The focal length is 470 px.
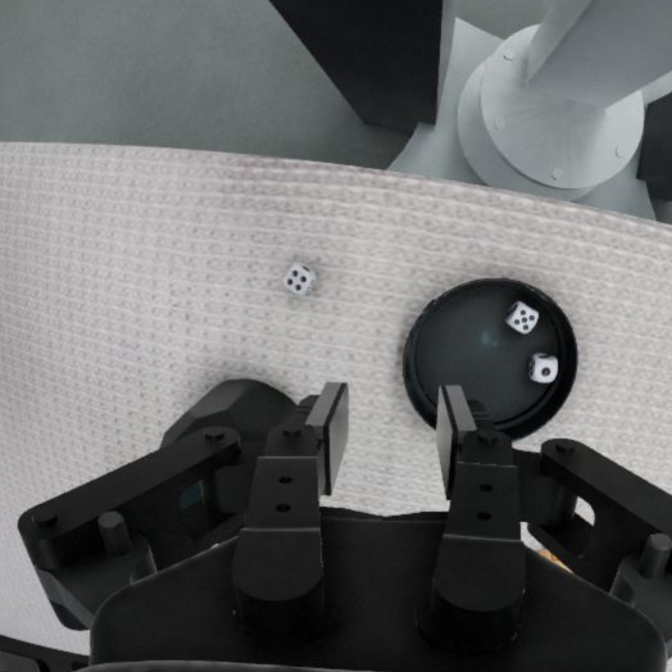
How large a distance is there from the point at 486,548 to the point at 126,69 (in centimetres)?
117.3

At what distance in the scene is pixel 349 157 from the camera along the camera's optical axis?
0.853 meters

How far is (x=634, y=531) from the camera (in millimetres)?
71

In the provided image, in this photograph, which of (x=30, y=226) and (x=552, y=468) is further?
(x=30, y=226)

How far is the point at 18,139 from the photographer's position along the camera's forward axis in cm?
100.0

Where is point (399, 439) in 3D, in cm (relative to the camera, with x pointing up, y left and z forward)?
(-5.5, -3.2, 24.0)

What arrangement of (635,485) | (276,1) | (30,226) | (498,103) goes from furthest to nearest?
(498,103) > (276,1) > (30,226) > (635,485)

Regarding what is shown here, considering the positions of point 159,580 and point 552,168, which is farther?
point 552,168

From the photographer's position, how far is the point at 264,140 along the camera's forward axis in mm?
876

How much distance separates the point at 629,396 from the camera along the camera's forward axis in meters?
0.210

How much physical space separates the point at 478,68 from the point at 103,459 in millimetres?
735

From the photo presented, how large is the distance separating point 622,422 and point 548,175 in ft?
1.396

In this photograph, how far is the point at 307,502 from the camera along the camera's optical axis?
3.04 inches

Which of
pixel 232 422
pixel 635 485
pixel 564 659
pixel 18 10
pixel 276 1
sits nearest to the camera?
pixel 564 659

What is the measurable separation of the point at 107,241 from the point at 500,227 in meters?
0.215

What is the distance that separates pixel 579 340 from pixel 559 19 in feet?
1.136

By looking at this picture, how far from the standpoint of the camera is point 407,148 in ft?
2.320

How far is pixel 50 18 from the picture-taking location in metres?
0.898

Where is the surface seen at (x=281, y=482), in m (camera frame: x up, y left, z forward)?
(-0.028, 0.011, 0.085)

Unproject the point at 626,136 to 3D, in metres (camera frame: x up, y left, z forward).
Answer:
(0.260, -0.385, 0.494)

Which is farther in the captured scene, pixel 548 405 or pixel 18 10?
pixel 18 10

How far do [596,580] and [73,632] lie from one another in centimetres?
52.3

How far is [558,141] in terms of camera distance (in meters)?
0.517
